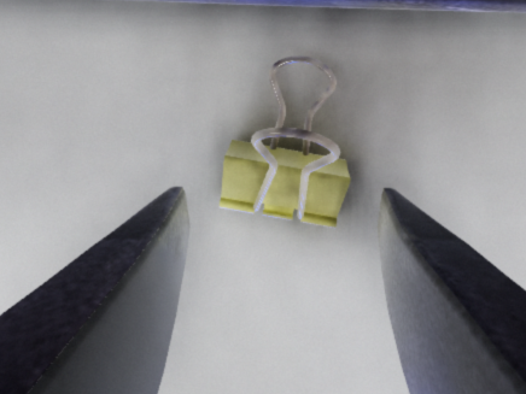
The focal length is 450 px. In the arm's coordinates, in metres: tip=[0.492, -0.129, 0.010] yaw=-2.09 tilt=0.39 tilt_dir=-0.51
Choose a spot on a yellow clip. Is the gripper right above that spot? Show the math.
Yellow clip: pixel (287, 177)
Going straight down, the gripper lands at: (277, 202)
Gap right in the picture ≈ 0.002 m
Gap up in the picture ≈ 0.006 m
Picture right, in the arm's axes = (cos(yaw), sin(yaw)) = (cos(-2.09), sin(-2.09)) = (-0.496, -0.868)
Picture up, in the arm's axes = (-sin(yaw), cos(yaw)) = (0.868, -0.496)
Move = gap right · picture right + gap up · picture up = 0.002 · (-0.496, -0.868) + 0.006 · (0.868, -0.496) = (0.004, -0.005) m
New position = tip + move = (0.492, -0.129) + (0.004, -0.005) = (0.496, -0.134) m
Length of the move = √(0.004² + (-0.005)²) = 0.006 m
Lined up (within 0.02 m)? 0.006 < 0.02, so yes
